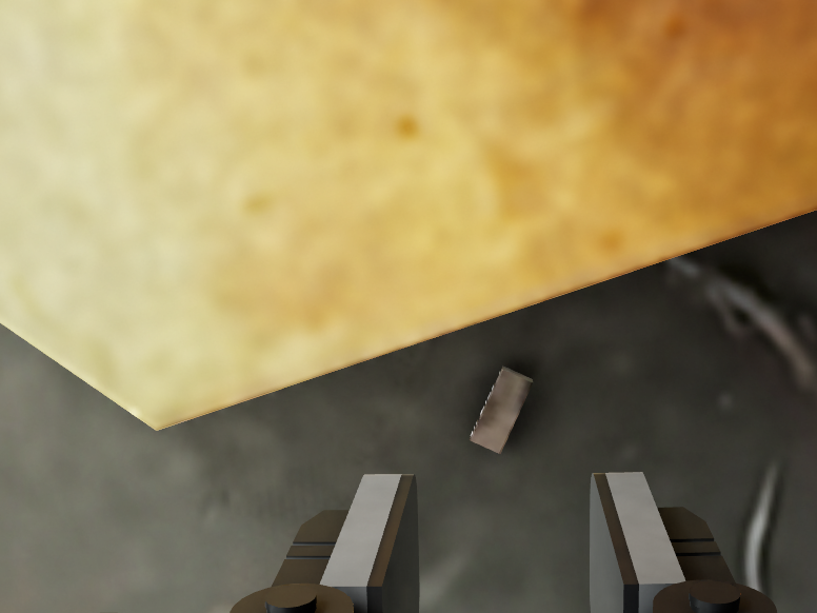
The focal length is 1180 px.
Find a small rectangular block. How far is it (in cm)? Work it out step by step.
Location: (496, 432)
Endpoints: (484, 447), (518, 373)
Size in the image = sqrt((518 - 484)**2 + (447 - 373)**2) = 81 px
Actual size ~ 1.4 cm
Distance from the camera = focal length * actual size / size in the image = 1180 * 1.4 / 81 = 20.4 cm
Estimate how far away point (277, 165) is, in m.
0.160
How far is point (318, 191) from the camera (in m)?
0.160
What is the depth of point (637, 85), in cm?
15.9
